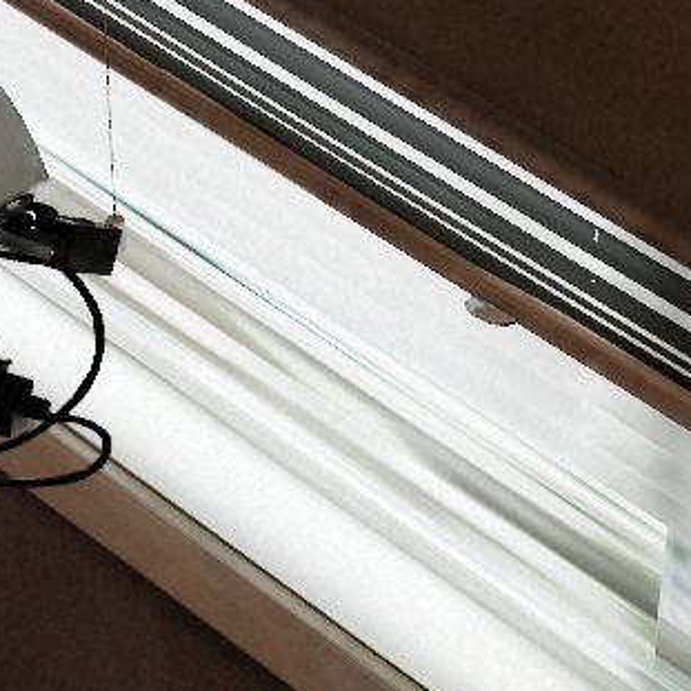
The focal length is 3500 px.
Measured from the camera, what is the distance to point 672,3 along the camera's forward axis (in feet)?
5.460

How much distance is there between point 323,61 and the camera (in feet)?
6.302

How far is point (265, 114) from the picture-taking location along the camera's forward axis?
198.6 cm

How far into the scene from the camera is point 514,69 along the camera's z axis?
69.89 inches

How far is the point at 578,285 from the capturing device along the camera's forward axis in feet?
6.034

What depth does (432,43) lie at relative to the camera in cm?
181.6

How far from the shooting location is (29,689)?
94.38 inches
